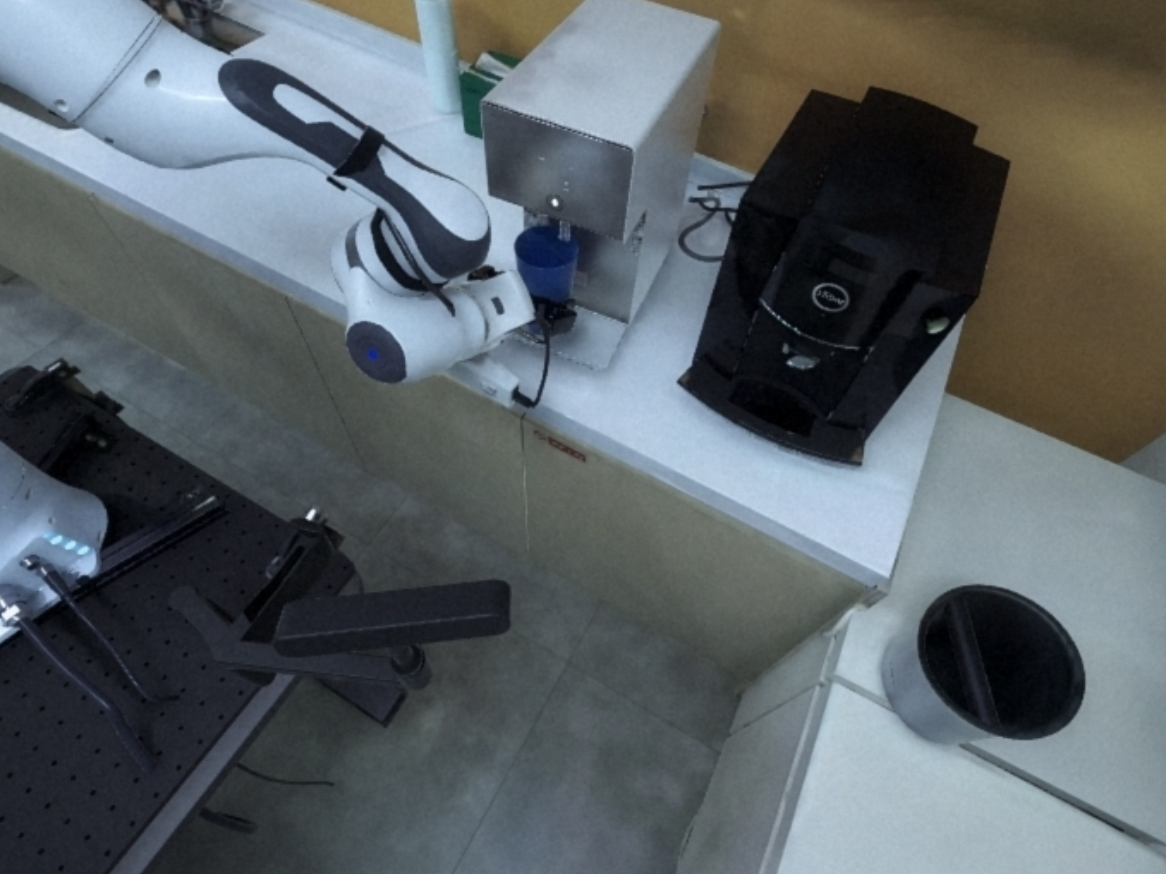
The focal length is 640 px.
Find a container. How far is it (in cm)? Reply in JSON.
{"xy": [1039, 673], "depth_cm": 77.4}
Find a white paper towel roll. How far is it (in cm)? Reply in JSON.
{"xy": [435, 48], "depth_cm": 118.9}
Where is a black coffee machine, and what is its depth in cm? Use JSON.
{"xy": [881, 232], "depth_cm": 68.9}
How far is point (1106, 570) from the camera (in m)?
1.012
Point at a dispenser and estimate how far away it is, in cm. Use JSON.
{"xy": [631, 84], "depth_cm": 72.3}
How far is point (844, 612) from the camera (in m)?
0.963
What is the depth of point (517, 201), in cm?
76.9
